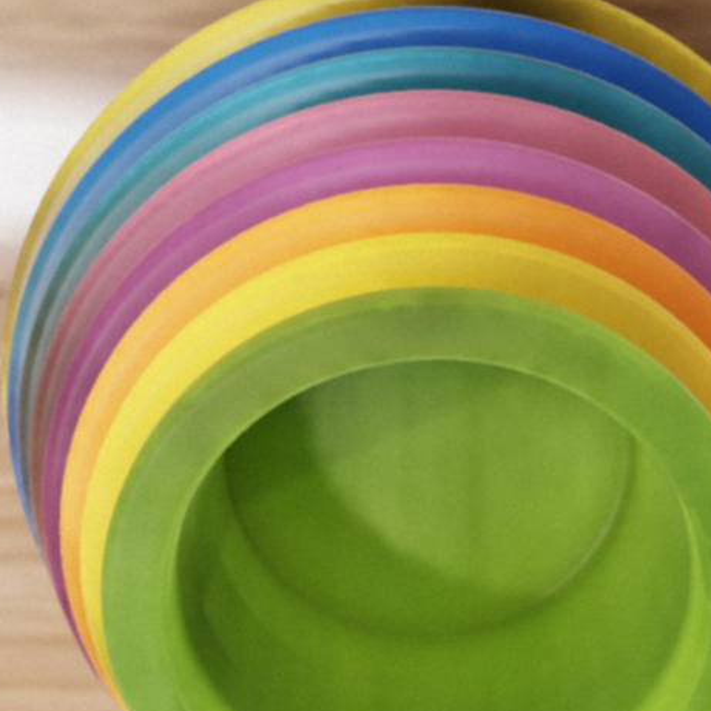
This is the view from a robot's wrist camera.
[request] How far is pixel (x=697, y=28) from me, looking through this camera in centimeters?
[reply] 17.0
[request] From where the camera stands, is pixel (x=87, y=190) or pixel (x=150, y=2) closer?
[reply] pixel (x=87, y=190)
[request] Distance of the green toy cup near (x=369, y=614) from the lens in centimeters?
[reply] 13.7
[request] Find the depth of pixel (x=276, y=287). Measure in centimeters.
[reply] 10.0
